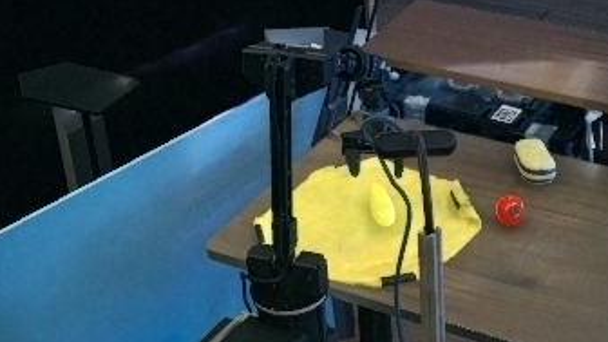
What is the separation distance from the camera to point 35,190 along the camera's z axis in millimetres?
3271

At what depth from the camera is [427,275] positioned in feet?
4.956

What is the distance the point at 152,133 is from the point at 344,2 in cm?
56.6

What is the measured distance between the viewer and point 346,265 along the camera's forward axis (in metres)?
1.943

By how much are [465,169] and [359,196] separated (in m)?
0.176

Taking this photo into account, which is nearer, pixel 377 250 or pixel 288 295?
pixel 288 295

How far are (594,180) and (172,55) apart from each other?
4.692 ft

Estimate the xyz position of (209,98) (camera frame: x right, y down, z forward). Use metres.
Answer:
(-0.228, -0.174, 3.368)

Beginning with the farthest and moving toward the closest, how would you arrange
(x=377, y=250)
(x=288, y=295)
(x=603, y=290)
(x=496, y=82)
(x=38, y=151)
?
1. (x=38, y=151)
2. (x=496, y=82)
3. (x=377, y=250)
4. (x=603, y=290)
5. (x=288, y=295)

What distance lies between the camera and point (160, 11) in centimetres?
320.6

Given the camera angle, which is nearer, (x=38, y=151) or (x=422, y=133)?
(x=422, y=133)

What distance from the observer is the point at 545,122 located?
220.1 cm

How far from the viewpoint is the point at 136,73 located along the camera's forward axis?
3250mm

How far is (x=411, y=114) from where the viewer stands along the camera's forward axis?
2.273m

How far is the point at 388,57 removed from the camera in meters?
2.248

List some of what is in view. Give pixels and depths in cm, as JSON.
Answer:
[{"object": "yellow toy banana", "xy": [380, 214], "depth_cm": 199.4}]

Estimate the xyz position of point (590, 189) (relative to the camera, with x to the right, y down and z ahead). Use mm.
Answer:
(426, 27, 2062)

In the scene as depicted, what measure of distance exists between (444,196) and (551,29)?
39.6 cm
